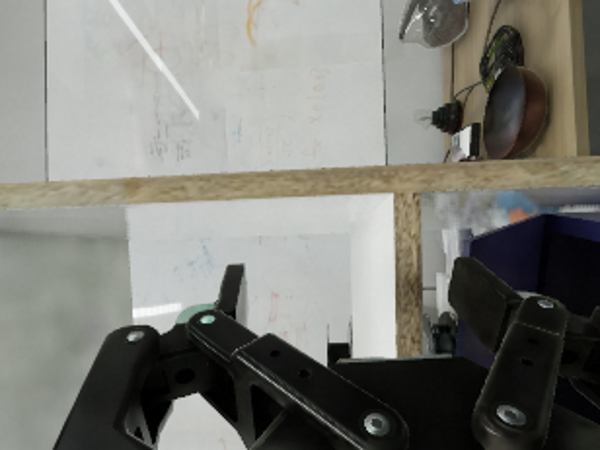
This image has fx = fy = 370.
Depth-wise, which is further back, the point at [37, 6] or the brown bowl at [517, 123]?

the point at [37, 6]

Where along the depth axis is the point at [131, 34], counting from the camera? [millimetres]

1460 mm

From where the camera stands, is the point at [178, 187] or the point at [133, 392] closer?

the point at [133, 392]

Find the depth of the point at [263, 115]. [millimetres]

1369 mm

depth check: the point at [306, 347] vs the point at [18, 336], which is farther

the point at [306, 347]

